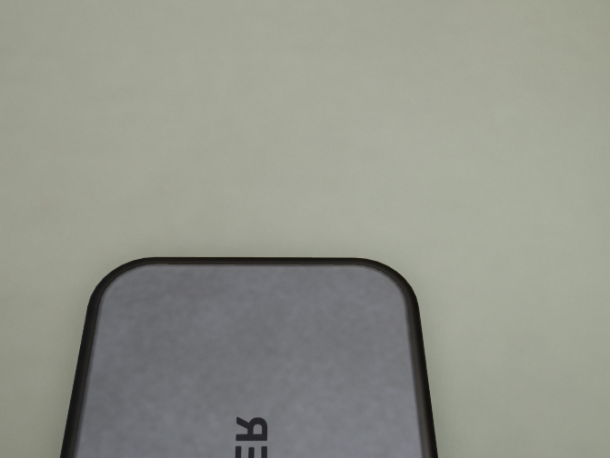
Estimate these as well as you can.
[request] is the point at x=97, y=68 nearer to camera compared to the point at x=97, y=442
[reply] Nope
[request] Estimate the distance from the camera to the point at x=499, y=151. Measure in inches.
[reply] About 6.1 inches
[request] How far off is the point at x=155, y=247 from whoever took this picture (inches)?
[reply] About 5.4 inches
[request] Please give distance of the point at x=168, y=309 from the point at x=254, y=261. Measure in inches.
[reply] About 0.5 inches
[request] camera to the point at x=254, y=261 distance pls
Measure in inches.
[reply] About 3.9 inches
